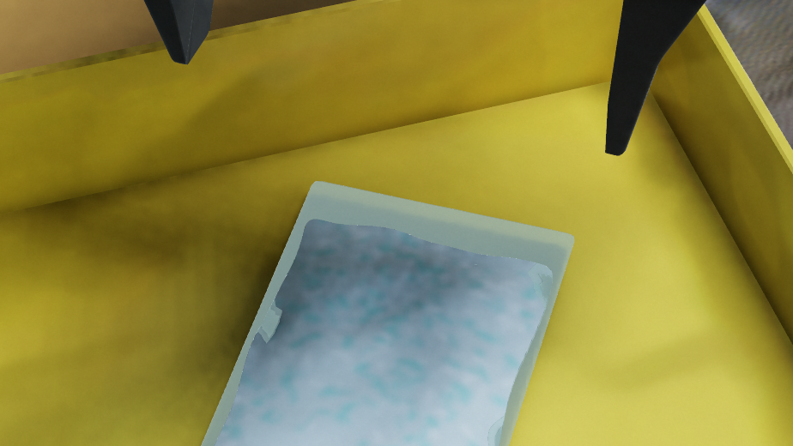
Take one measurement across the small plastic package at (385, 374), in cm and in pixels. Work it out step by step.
Real size ≈ 6.6 cm
Edge pixels: (249, 331), (517, 417)
Apparent size = √((517 - 249)² + (417 - 331)²) = 281 px
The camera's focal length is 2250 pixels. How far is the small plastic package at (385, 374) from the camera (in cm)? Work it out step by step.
Depth = focal length · real size / apparent size = 2250 · 6.6 / 281 = 52.8 cm
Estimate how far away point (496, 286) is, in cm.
52.6
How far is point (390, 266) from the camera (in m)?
0.53
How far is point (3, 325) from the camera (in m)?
0.53
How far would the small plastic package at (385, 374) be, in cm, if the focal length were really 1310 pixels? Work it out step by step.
Depth = focal length · real size / apparent size = 1310 · 6.6 / 281 = 30.8 cm
